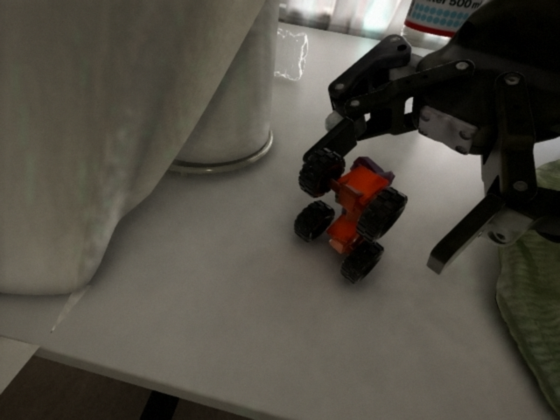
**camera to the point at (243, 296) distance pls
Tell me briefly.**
Around 16.1 cm.

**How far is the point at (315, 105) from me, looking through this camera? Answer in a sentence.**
Its depth is about 36.7 cm.

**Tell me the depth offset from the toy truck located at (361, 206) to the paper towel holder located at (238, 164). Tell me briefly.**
Just about 9.2 cm.

